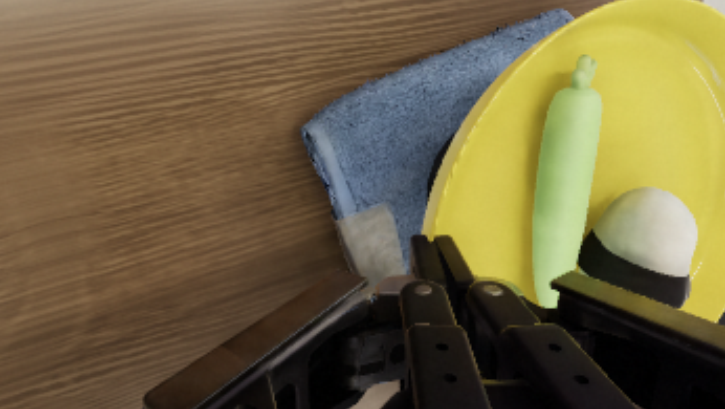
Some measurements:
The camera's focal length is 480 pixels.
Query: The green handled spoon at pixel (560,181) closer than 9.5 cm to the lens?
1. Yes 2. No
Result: 2
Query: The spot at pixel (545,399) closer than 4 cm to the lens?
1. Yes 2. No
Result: 2
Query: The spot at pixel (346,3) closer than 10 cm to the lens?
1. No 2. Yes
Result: 1
